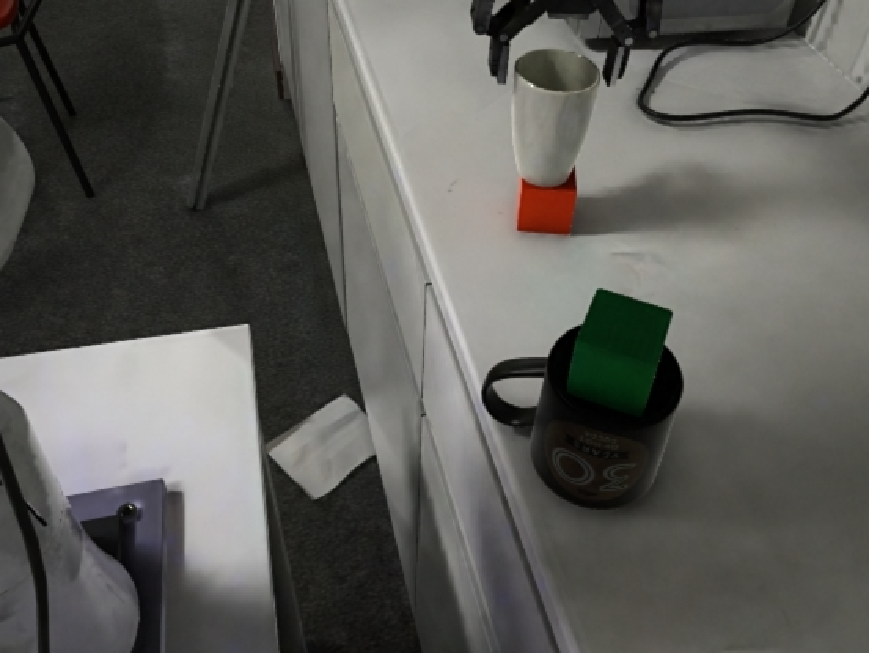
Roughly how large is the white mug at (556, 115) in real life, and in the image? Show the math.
Physical span ≈ 11.6 cm
Edges: (556, 48), (556, 185)
Span in pixels = 185 - 48 = 137 px
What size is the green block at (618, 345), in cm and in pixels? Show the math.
Physical span ≈ 6.8 cm
Edges: (601, 404), (633, 299)
Span in pixels = sqrt((633 - 601)^2 + (404 - 299)^2) = 110 px
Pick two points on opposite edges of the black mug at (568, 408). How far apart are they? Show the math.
Physical span ≈ 12.6 cm
Edges: (484, 381), (667, 440)
Span in pixels = sqrt((667 - 484)^2 + (440 - 381)^2) = 192 px
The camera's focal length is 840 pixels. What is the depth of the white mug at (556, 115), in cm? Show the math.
Depth = focal length * physical span / span in pixels = 840 * 11.6 / 137 = 71.1 cm
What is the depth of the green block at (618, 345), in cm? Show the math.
Depth = focal length * physical span / span in pixels = 840 * 6.8 / 110 = 51.9 cm
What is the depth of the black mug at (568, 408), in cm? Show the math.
Depth = focal length * physical span / span in pixels = 840 * 12.6 / 192 = 55.1 cm
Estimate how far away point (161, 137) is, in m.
2.287
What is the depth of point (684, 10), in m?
1.013
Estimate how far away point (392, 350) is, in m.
1.081
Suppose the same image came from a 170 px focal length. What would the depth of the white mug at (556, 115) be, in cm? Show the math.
Depth = focal length * physical span / span in pixels = 170 * 11.6 / 137 = 14.4 cm
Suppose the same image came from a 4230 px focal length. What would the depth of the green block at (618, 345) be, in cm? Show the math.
Depth = focal length * physical span / span in pixels = 4230 * 6.8 / 110 = 261.5 cm
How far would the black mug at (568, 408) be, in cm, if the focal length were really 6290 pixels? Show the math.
Depth = focal length * physical span / span in pixels = 6290 * 12.6 / 192 = 412.8 cm
